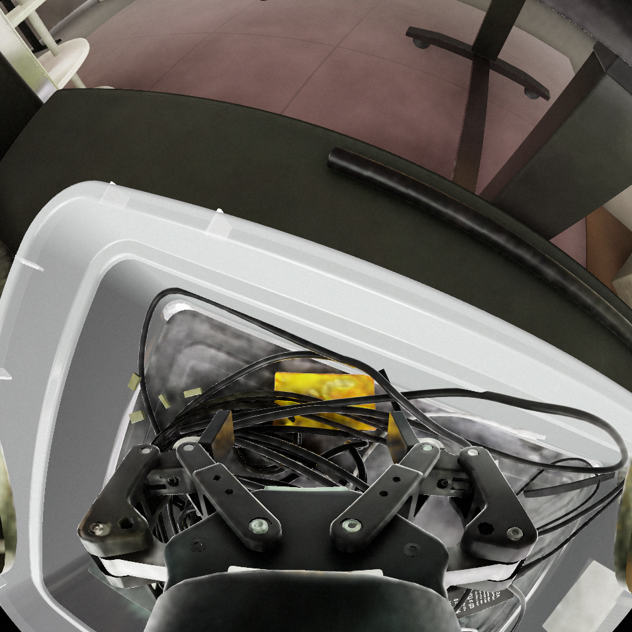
what is distance between the black cables at (x=280, y=449) and the black rod at (x=514, y=250)
(Unit: cm) Just the number. 27.8
what is distance between the surface at (x=531, y=92) and the surface at (x=344, y=141)
(Unit: cm) Just the number. 128.5
what is distance between the surface at (x=288, y=481) and the surface at (x=546, y=288)
(Unit: cm) Just the number. 31.8
